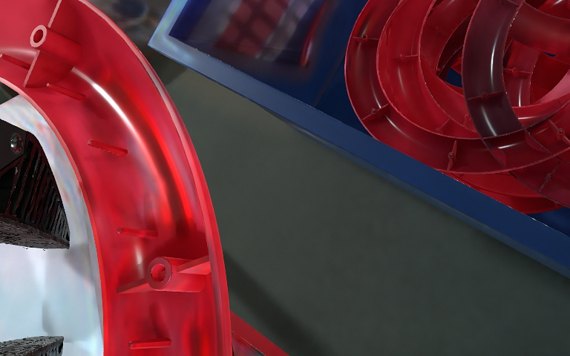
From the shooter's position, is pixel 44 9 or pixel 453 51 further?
pixel 453 51

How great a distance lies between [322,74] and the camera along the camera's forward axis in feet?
3.13

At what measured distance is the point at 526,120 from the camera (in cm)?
62.9

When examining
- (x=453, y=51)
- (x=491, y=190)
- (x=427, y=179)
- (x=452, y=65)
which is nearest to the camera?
(x=427, y=179)

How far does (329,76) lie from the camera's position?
978 millimetres

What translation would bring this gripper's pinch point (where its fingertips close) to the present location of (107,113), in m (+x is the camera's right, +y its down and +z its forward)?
(0.018, -0.062, 0.001)

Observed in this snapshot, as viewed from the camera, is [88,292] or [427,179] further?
[427,179]

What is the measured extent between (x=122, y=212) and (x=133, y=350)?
0.04 m

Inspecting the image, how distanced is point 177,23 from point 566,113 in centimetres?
42.7

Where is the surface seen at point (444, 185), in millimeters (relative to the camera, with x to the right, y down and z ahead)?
(137, 7, 470)

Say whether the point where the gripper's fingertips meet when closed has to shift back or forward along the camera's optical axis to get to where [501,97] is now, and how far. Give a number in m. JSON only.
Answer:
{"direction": "forward", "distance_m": 0.370}

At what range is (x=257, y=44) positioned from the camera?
30.09 inches

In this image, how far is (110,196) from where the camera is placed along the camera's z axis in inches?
6.70

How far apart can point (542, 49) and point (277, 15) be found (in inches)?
13.73

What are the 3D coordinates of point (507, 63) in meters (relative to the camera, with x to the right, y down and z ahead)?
(0.281, -0.145, 0.690)

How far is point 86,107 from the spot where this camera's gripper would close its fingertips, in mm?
66

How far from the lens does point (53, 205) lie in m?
0.17

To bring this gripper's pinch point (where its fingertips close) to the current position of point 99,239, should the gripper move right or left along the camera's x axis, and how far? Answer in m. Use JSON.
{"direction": "right", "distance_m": 0.026}

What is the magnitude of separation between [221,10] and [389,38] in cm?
21.0

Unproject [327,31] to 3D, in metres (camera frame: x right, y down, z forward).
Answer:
(0.070, -0.242, 0.900)

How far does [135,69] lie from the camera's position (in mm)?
180

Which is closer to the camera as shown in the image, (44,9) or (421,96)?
(44,9)

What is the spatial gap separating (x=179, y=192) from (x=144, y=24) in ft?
3.27

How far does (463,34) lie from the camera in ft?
2.61

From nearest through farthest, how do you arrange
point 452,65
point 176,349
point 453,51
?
1. point 176,349
2. point 453,51
3. point 452,65

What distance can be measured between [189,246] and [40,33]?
98 mm

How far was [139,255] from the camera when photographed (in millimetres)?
165
